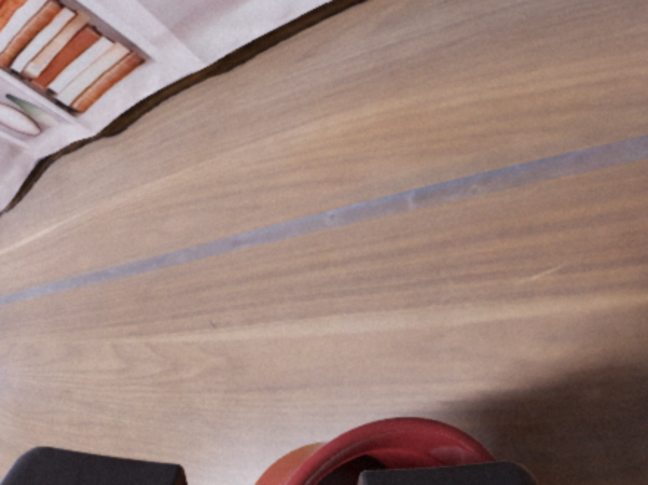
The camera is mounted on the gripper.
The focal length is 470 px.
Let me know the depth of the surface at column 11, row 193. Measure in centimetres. 70.9 centimetres
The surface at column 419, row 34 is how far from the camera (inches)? 13.9 inches
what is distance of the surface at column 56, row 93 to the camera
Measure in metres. 0.484 metres
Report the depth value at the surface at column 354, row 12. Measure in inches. 15.9 inches
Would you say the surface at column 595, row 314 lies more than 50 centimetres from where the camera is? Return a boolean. false
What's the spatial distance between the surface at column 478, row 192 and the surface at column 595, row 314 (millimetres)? 104 millimetres
